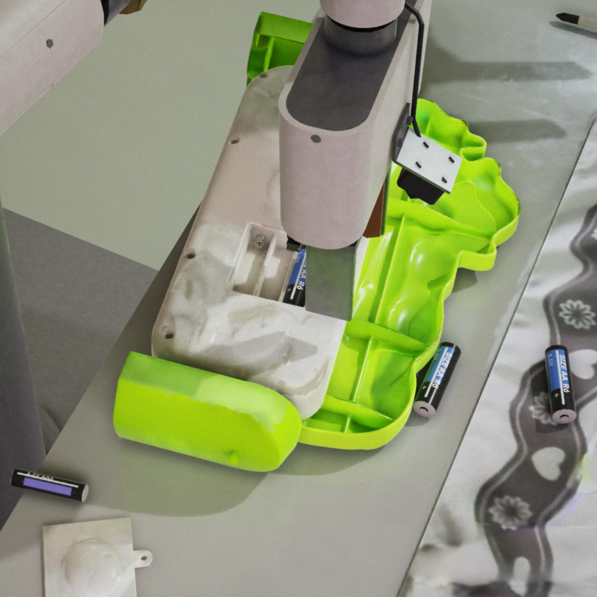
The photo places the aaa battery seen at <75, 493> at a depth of 956 millimeters.
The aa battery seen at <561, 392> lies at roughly 997 millimeters from the camera.
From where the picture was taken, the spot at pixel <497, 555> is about 941 millimeters away.
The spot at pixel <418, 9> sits 872 millimeters from the camera.
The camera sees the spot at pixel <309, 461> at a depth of 983 millimeters.
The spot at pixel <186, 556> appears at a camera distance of 941 millimeters.
